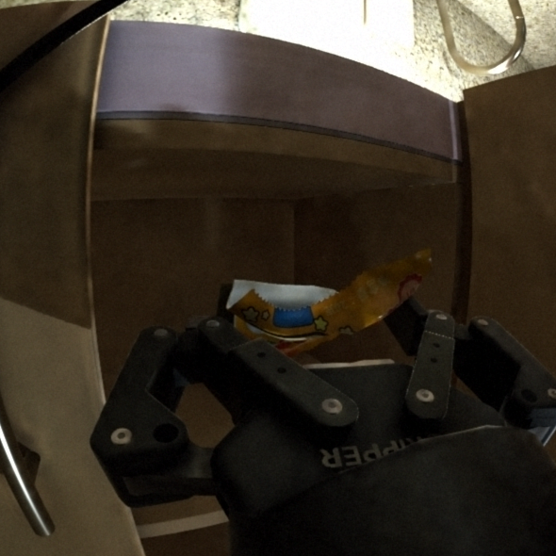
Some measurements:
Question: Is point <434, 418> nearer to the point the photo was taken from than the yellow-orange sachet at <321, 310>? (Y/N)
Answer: Y.

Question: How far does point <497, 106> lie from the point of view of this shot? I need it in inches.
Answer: Roughly 7.4 in from the viewpoint.

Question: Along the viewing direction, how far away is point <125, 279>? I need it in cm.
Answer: About 41.5 cm from the camera.

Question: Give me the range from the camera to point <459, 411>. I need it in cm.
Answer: I'd estimate 8.0 cm.

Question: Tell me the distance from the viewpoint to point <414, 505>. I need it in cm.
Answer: Close to 3.4 cm.

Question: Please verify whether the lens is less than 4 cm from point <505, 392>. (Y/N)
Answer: N.

